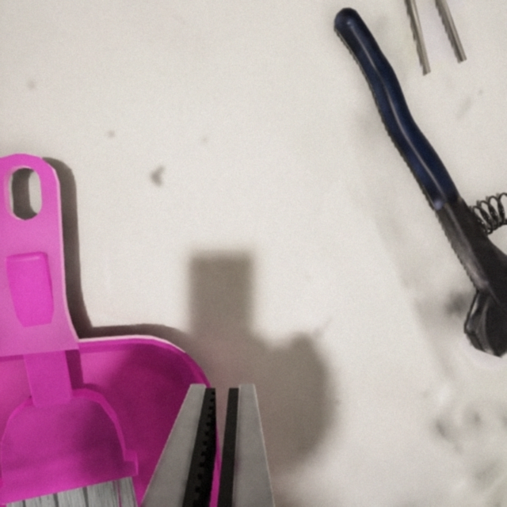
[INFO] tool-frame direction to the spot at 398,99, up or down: up
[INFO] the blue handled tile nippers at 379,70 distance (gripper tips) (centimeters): 15.9
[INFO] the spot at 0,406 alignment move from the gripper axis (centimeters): 9.0 to the left, then 2.0 down
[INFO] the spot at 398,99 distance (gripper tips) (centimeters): 15.3
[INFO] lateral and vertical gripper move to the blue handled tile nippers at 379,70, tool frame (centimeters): 6.3 to the right, then 11.1 up
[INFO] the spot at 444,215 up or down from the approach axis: up
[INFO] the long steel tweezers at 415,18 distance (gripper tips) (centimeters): 18.7
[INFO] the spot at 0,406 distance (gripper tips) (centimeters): 10.2
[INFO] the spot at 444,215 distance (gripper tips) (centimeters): 13.9
